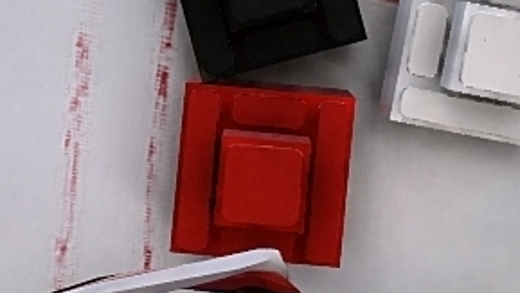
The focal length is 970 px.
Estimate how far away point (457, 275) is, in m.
0.20
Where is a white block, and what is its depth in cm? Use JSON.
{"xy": [465, 58], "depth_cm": 16.9}
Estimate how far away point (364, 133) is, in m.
0.20
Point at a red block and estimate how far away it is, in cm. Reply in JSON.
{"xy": [288, 168], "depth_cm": 16.9}
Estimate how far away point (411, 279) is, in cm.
20.0
